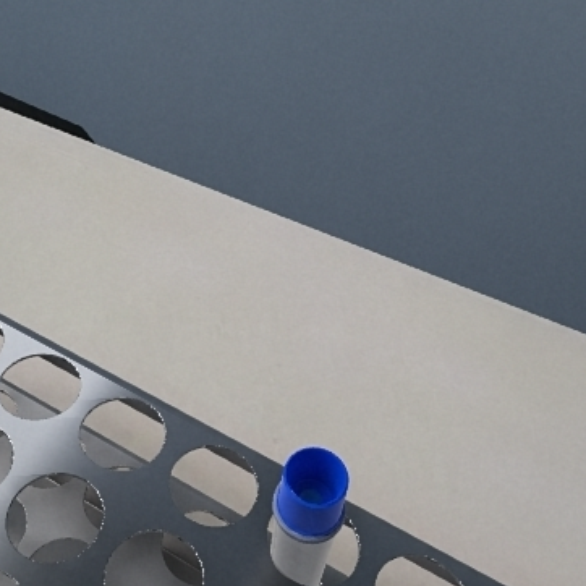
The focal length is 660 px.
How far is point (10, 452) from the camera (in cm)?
19.6
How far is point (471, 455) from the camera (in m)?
0.277
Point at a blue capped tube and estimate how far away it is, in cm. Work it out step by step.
Position in the image: (300, 560)
Edge pixels: (273, 527), (331, 545)
Span in the image = √((331 - 273)² + (545 - 527)²) = 61 px
Actual span ≈ 1.2 cm
Depth = focal length × actual span / span in the image = 660 × 1.2 / 61 = 13.0 cm
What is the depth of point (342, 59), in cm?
61.7
